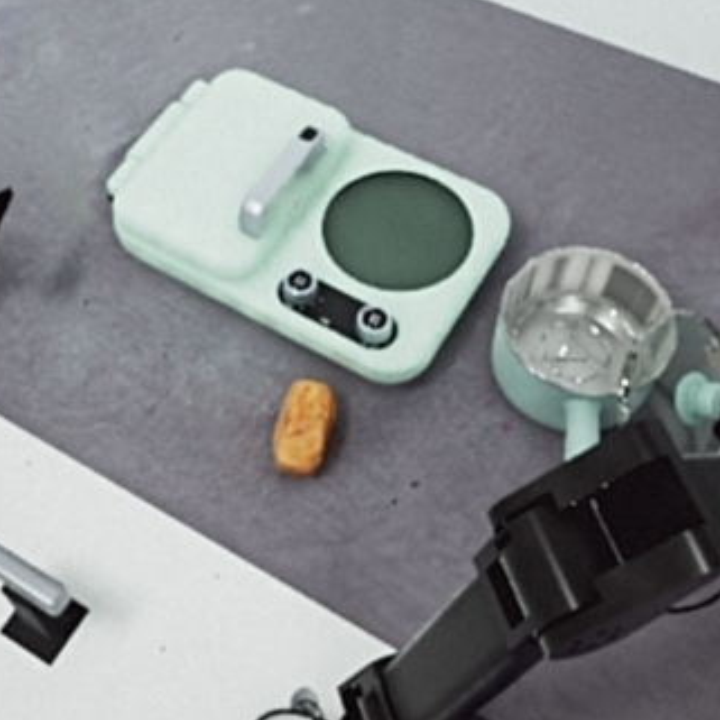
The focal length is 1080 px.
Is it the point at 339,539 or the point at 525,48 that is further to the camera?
the point at 525,48

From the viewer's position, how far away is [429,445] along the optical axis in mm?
1072

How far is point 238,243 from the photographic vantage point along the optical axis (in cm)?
107.7

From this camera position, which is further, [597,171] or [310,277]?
[597,171]

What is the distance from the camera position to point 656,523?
0.60m

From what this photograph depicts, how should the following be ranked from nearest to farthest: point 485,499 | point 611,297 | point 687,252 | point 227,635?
point 227,635 < point 485,499 < point 611,297 < point 687,252

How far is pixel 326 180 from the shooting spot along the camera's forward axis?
3.784 ft

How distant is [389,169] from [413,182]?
3.0cm

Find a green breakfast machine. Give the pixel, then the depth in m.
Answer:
(364,279), 1.108 m

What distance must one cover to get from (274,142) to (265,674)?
538 mm

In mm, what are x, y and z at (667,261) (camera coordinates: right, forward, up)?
(325, 1188, 106)

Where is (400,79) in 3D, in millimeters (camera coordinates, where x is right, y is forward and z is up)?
(48, 1309, 340)

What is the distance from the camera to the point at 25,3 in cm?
136.2

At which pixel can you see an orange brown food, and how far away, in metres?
(301, 425), 1.023 metres

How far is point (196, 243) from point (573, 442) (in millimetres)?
409

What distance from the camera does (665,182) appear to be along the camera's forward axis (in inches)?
48.85

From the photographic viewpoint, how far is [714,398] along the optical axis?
3.272 ft

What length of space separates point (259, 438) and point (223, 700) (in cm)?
25.2

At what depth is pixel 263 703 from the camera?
0.94m
